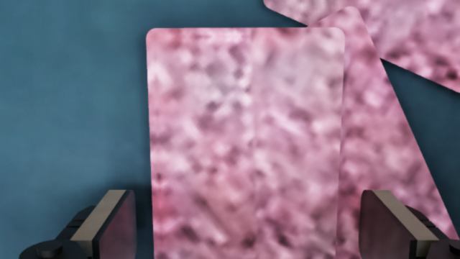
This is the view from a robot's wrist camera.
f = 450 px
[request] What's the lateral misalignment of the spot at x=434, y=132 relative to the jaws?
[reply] Should be 5.9 centimetres to the right.
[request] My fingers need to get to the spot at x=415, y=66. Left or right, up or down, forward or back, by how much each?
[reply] 5.0 centimetres to the right, 4.7 centimetres up and 0.5 centimetres forward to reach the spot at x=415, y=66.
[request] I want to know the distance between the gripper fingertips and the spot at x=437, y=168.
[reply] 6.3 centimetres.
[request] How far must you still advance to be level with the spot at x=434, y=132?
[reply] 0.8 centimetres from the fingertips.
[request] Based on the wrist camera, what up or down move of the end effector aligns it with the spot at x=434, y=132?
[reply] Approximately 2.6 centimetres up.
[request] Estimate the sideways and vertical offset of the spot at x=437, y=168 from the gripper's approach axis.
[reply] The alignment correction needed for the spot at x=437, y=168 in the end effector's frame is 6.1 centimetres to the right and 1.4 centimetres up.
